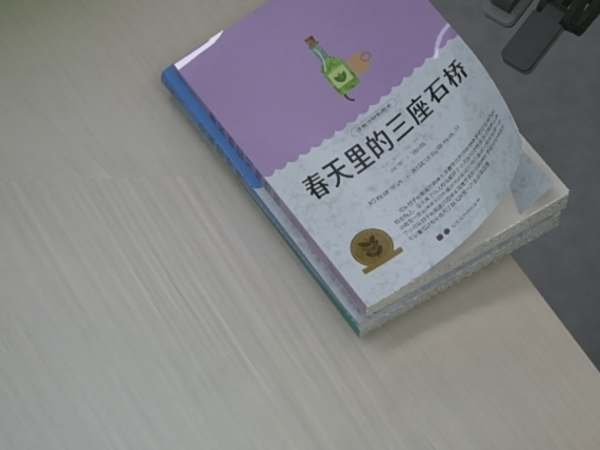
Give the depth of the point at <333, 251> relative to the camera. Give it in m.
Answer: 1.42
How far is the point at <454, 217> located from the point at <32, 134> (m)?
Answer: 0.27
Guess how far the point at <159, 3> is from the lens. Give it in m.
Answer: 1.56
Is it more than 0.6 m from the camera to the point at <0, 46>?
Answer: yes
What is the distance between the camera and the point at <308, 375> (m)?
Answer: 1.42
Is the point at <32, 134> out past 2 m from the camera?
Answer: no
